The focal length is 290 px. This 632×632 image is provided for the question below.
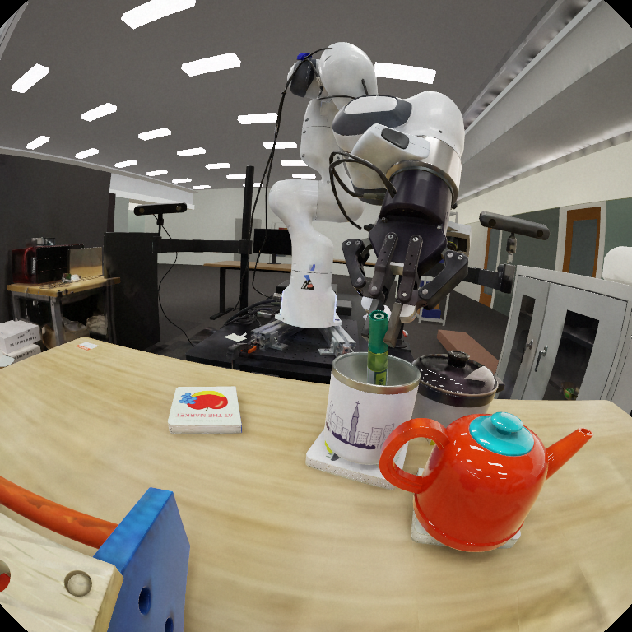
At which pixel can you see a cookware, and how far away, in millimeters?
(434, 374), 335 millimeters

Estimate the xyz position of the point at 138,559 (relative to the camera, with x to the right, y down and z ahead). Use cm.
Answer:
(-7.0, 9.6, 7.3)

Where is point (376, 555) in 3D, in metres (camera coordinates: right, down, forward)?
(0.047, 0.186, 0.173)

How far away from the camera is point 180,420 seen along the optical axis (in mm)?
309

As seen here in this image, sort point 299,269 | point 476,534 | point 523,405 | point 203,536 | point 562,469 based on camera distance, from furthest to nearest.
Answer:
point 299,269 > point 523,405 > point 562,469 > point 203,536 > point 476,534

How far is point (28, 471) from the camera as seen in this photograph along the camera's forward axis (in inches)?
6.54

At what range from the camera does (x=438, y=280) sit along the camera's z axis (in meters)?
0.24

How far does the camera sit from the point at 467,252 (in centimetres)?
34.0

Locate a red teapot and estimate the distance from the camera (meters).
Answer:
[464, 474], 0.162 meters

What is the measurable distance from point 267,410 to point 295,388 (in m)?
0.08

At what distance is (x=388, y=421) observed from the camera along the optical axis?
250 millimetres

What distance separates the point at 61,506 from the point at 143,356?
440mm

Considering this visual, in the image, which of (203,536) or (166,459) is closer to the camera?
(203,536)

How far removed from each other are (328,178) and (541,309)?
1.19 meters

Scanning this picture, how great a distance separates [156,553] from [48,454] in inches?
9.82

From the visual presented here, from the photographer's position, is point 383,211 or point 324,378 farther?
point 324,378

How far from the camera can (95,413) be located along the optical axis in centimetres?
29.9

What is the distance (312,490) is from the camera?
24.7 cm

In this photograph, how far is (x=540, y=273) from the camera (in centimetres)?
124.2
